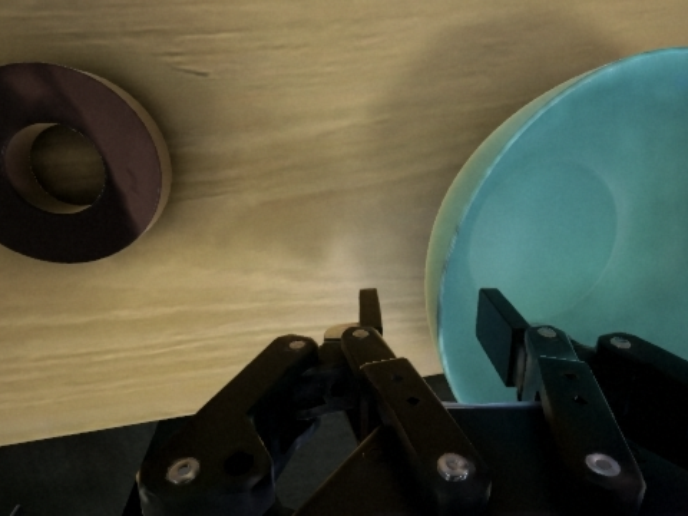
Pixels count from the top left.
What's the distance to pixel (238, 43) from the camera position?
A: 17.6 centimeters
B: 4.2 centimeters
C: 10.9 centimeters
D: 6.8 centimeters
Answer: A
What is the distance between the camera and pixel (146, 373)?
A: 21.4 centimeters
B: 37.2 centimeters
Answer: A
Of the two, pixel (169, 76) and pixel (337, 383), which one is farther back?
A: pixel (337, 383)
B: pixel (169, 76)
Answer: B
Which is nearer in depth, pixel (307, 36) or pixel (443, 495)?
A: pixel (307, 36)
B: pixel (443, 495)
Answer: B
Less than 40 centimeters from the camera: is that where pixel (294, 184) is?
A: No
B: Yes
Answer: B
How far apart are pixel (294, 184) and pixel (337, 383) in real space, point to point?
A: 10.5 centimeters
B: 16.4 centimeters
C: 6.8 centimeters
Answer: A
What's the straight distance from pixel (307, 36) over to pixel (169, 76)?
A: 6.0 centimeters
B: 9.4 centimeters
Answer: A
